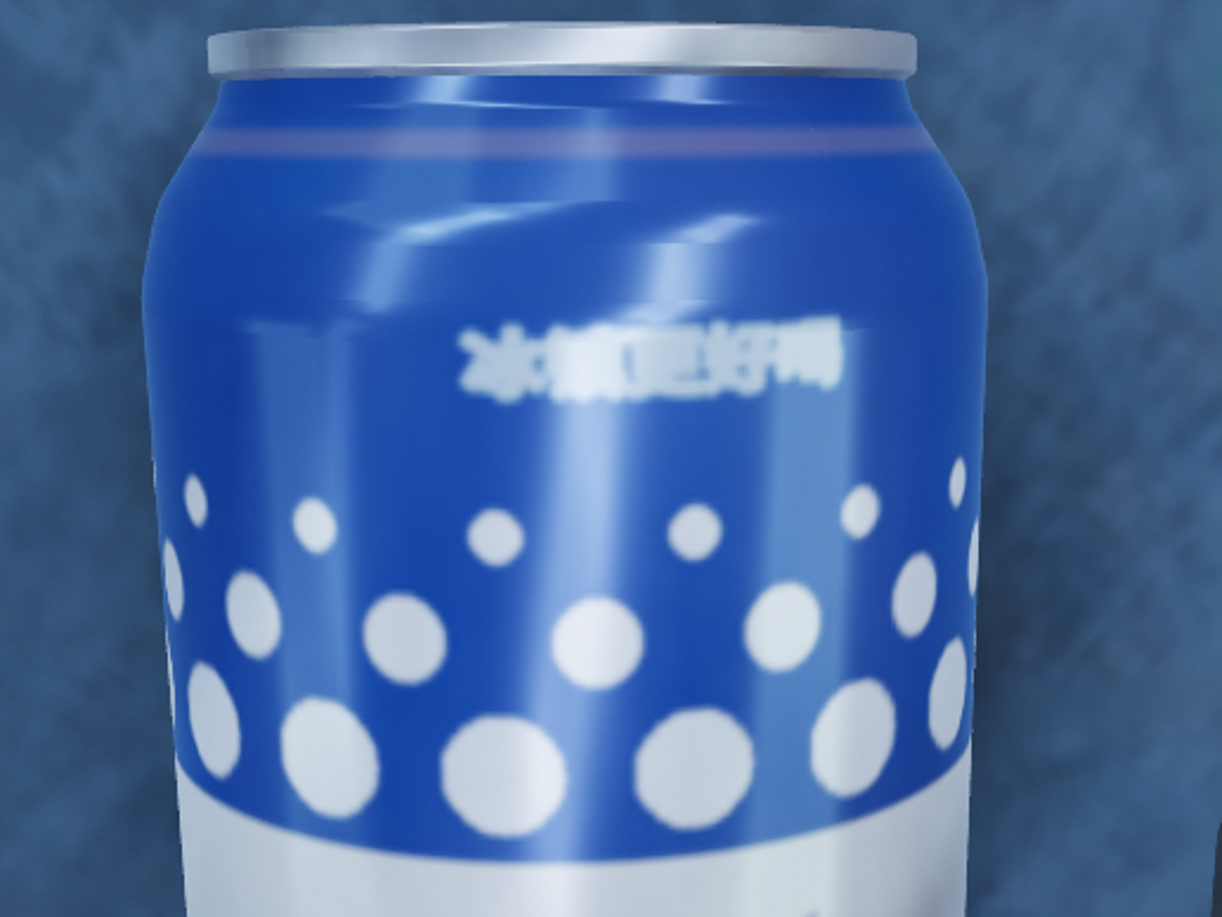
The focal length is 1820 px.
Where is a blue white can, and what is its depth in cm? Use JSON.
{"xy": [679, 454], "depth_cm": 11.4}
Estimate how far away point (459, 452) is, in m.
0.114
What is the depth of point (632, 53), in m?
0.114
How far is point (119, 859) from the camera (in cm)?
19.1
